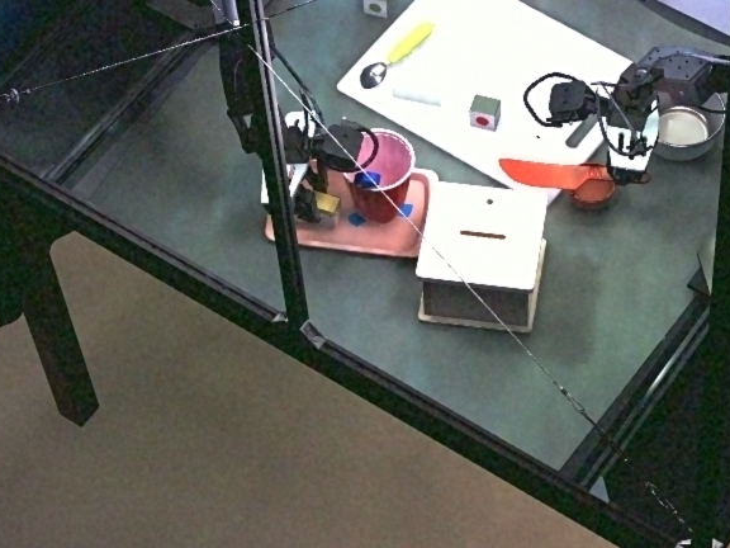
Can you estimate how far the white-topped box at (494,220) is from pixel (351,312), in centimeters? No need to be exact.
Approximately 23 centimetres
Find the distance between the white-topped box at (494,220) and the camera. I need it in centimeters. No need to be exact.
Approximately 281 centimetres
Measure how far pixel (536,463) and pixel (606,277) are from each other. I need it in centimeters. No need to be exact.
Approximately 30 centimetres
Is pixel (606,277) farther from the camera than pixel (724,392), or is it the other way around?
Pixel (606,277)
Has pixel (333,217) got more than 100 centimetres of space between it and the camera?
Yes
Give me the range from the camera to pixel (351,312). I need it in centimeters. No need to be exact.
Approximately 288 centimetres
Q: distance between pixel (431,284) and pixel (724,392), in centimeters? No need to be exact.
Approximately 57 centimetres
